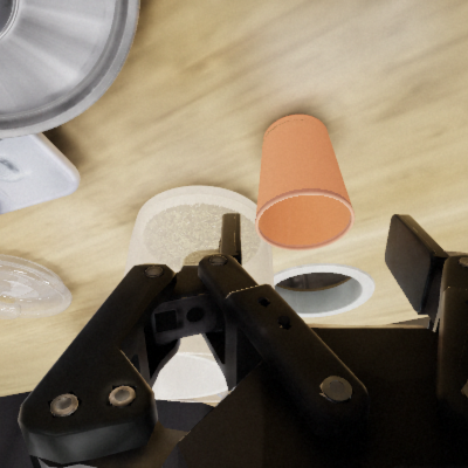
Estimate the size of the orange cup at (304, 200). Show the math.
Real size ≈ 6.1 cm
Opposite edges: (304, 114), (304, 250)
Apparent size = 250 - 114 = 136 px
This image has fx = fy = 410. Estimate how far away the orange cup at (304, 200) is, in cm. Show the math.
Depth = focal length · real size / apparent size = 410 · 6.1 / 136 = 18.4 cm
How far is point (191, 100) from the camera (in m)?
0.183
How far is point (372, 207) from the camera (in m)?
0.244
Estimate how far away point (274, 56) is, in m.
0.165
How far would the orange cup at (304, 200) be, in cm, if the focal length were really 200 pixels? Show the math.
Depth = focal length · real size / apparent size = 200 · 6.1 / 136 = 9.0 cm
